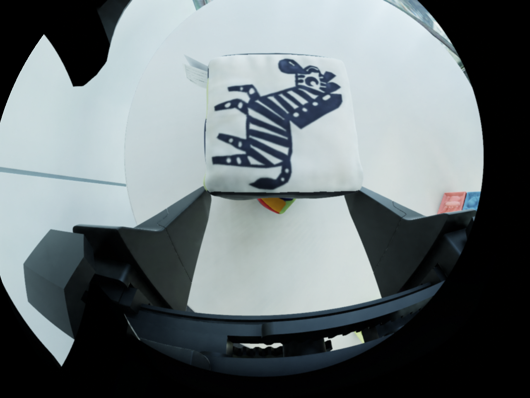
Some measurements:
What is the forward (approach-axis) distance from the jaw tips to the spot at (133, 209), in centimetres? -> 10.0 centimetres.
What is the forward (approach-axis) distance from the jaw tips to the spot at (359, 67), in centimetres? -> 22.8 centimetres.
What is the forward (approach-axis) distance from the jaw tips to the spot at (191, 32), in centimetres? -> 28.5 centimetres.
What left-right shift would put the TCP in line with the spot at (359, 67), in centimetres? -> 16.1 centimetres right, approximately.
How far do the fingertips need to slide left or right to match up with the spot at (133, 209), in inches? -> It's 8.2 inches left.
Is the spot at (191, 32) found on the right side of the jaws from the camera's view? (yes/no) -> no
